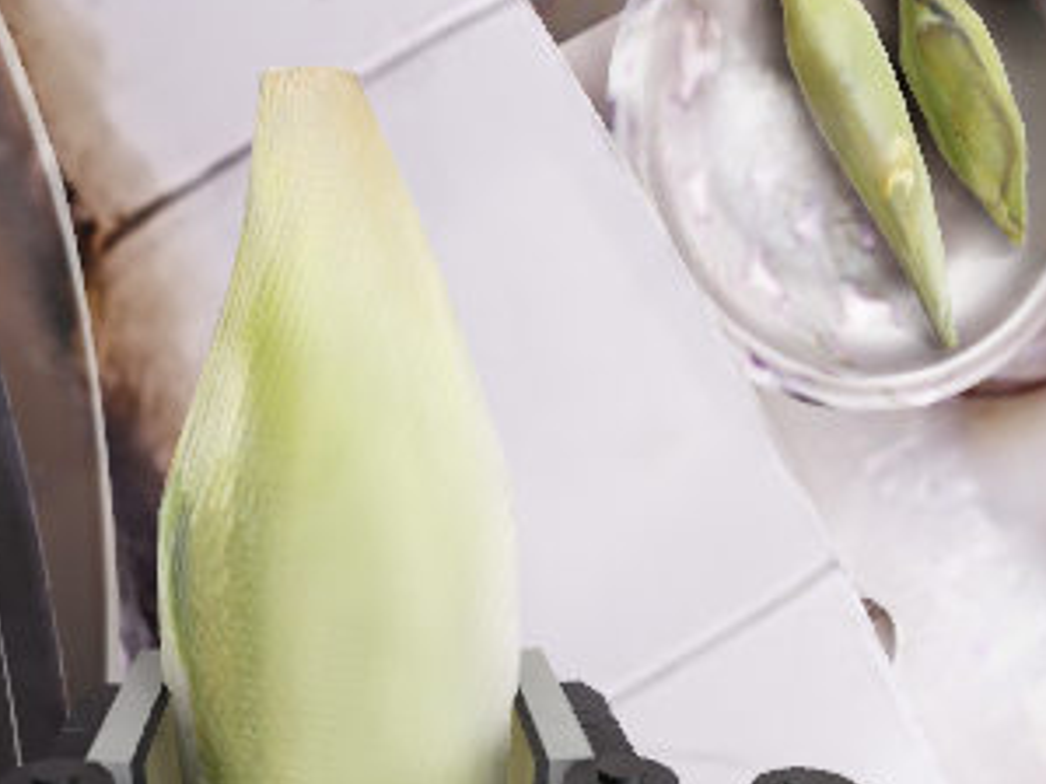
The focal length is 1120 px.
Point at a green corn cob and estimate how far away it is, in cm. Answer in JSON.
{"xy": [407, 596], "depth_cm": 11.5}
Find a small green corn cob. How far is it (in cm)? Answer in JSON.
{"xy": [953, 54], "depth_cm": 48.7}
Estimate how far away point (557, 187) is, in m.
0.23
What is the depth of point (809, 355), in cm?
53.1
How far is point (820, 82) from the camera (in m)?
0.50
